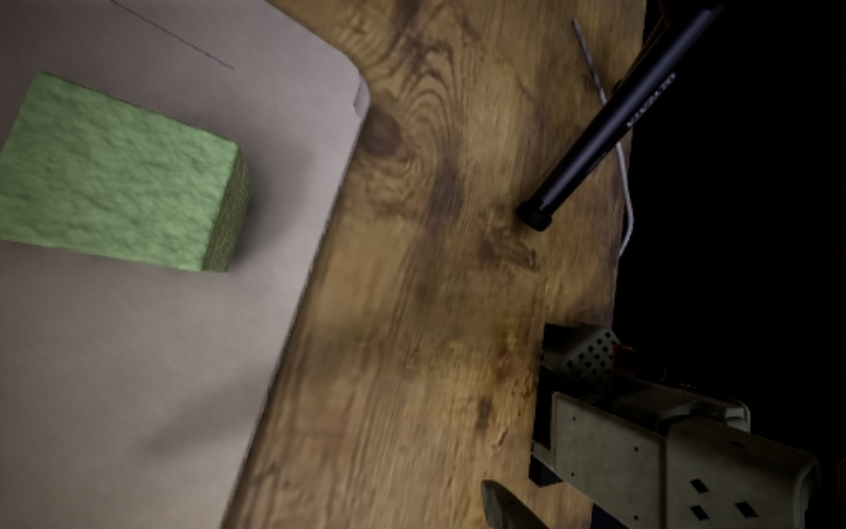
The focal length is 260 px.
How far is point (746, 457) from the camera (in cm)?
8.1
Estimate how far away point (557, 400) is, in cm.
13.5
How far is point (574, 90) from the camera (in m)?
0.212
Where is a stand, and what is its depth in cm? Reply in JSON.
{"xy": [651, 73], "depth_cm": 12.2}
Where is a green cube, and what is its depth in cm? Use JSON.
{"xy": [164, 210], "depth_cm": 5.8}
